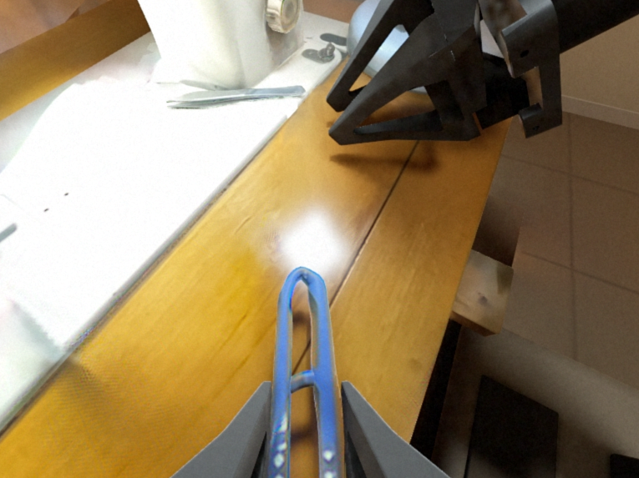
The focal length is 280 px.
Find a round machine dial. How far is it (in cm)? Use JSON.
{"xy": [281, 14], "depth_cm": 19.4}
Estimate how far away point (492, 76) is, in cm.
13.7
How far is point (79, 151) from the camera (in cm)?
18.7
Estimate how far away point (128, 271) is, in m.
0.144
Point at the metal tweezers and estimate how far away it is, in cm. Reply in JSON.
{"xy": [215, 97], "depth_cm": 20.6}
